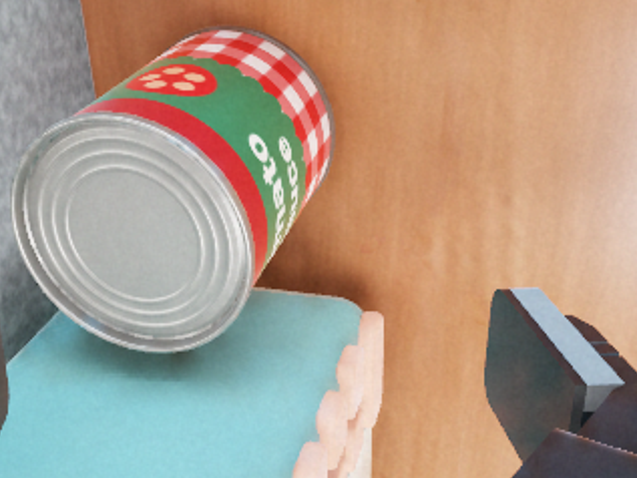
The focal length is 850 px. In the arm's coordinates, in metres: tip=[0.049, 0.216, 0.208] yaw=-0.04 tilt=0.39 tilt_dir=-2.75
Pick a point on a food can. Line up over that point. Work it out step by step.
Food can: pixel (220, 173)
Spot straight below the gripper: (385, 100)
Offset right in the image: about -0.022 m
Offset up in the image: about 0.007 m, after correcting for the viewing angle (in raw pixels, the point is below the landing spot)
Image right, in the arm's axes = (cos(yaw), sin(yaw)) = (cos(-0.04), sin(-0.04)) = (0.999, -0.040)
Image up, in the arm's axes = (-sin(yaw), cos(yaw)) = (0.040, 0.999)
Move = offset right * image right + offset up * image up = -0.022 * (0.999, -0.040) + 0.007 * (0.040, 0.999) = (-0.022, 0.008) m
New position = tip + move = (0.049, 0.216) + (-0.022, 0.008) = (0.027, 0.224) m
Length of the move = sqrt((-0.022)^2 + 0.008^2) = 0.023 m
Already lined up (within 0.02 m)? 0.023 >= 0.02, so no
